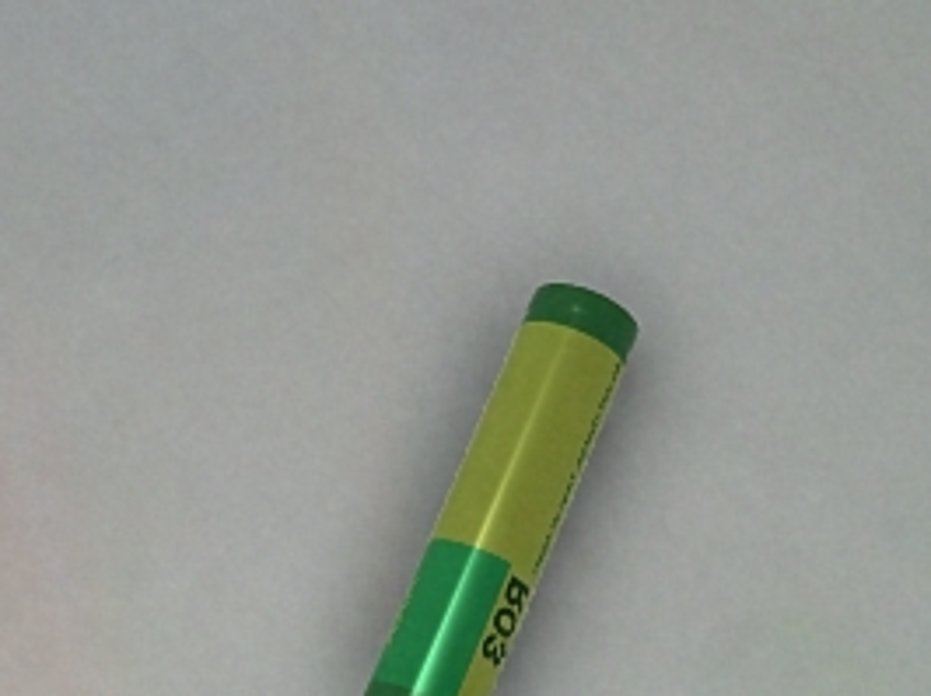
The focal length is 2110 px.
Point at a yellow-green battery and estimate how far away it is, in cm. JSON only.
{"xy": [502, 519], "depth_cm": 18.0}
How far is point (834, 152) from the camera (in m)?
0.200
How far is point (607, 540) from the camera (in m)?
0.190
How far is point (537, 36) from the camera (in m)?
0.204
